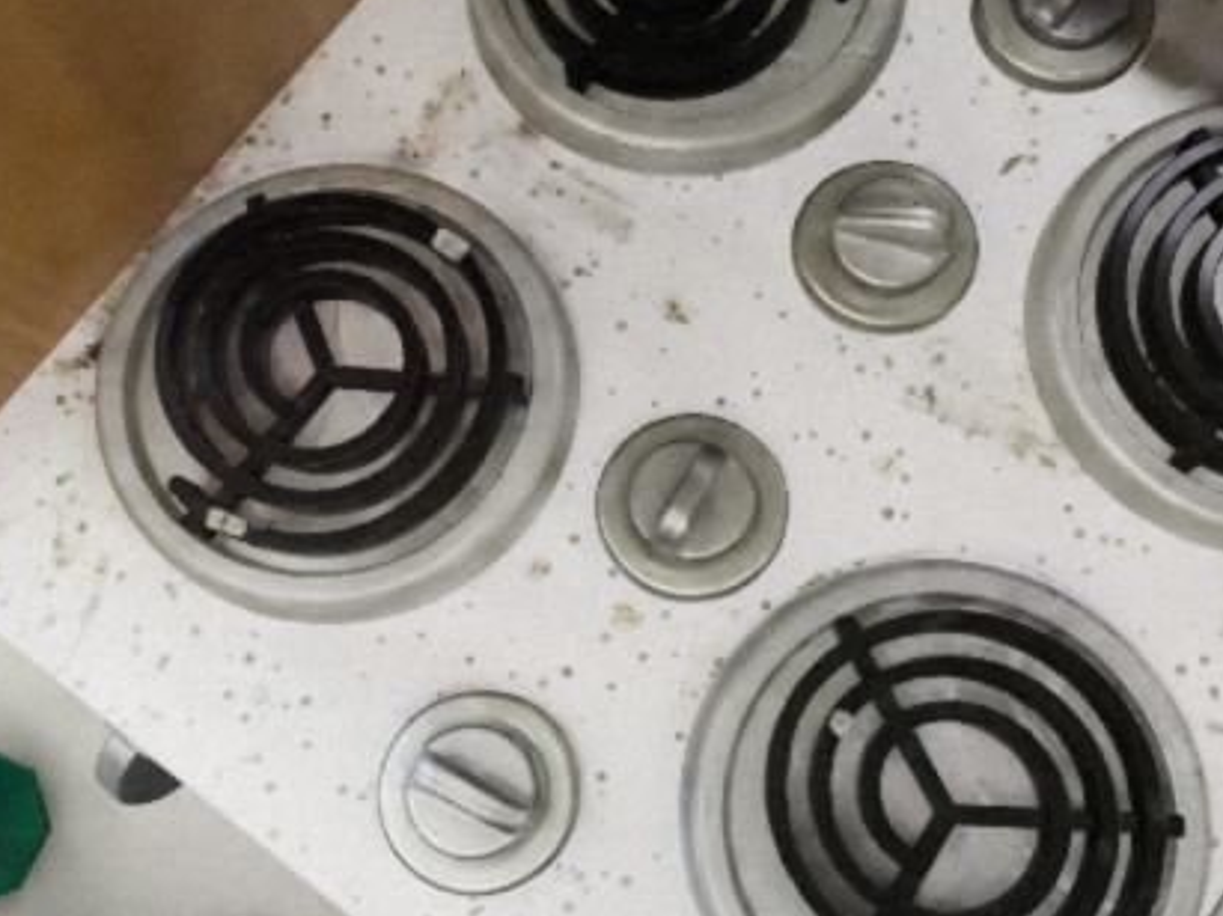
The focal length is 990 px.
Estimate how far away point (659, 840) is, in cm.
26.1
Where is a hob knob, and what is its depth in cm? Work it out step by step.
Position in the image: (703, 495)
Edge pixels: (627, 501), (755, 501)
Size in pixels = 755 - 627 = 128 px
Real size ≈ 3.4 cm
Distance from the camera = focal length * real size / size in pixels = 990 * 3.4 / 128 = 26.3 cm
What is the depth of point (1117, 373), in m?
0.27
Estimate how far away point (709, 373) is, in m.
0.28
